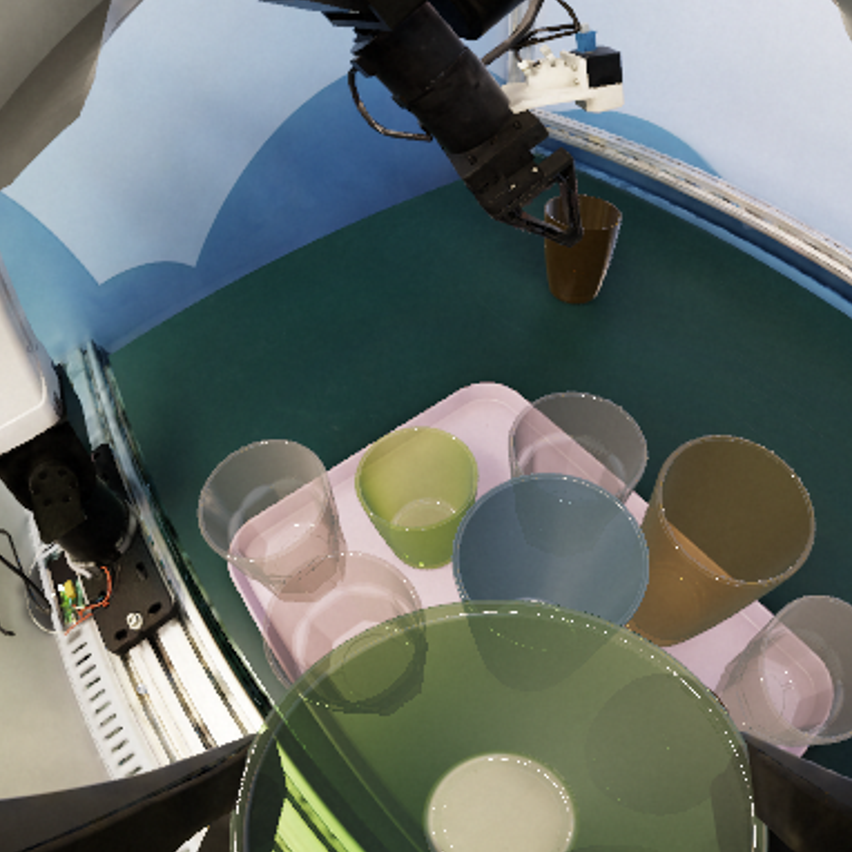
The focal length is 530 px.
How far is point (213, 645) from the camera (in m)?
0.307
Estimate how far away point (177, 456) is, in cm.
40.6
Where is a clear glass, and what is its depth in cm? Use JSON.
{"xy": [273, 511], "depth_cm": 34.0}
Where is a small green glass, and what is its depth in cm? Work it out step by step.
Position in the image: (409, 482)
Opposite edges: (390, 547), (438, 428)
Apparent span = √((438 − 390)² + (547 − 428)²) = 128 px
Real span ≈ 8.0 cm
Distance from the camera = focal length × real span ÷ apparent span = 530 × 8.0 ÷ 128 = 33.1 cm
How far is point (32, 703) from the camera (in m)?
0.249
